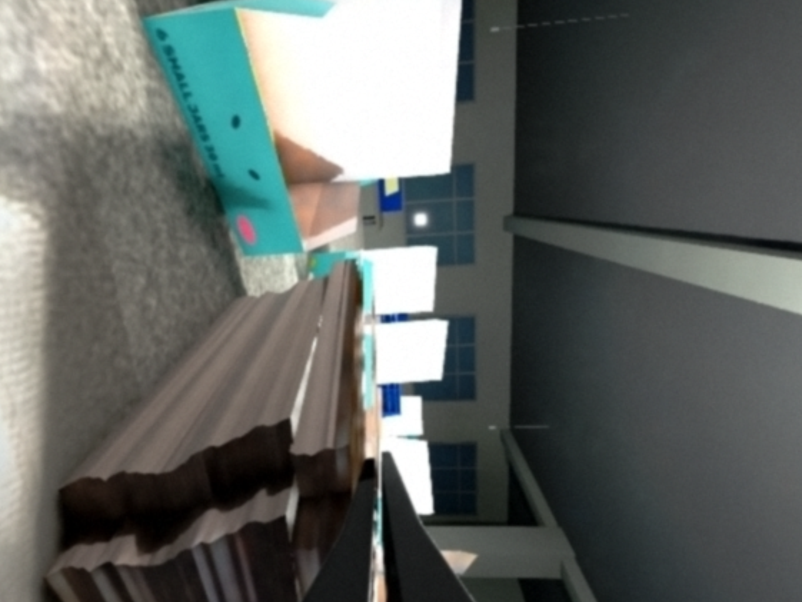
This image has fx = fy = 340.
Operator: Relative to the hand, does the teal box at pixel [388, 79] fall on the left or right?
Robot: right
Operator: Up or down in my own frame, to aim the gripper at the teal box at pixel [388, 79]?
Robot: up
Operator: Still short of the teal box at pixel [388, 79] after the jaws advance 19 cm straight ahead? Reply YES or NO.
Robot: YES
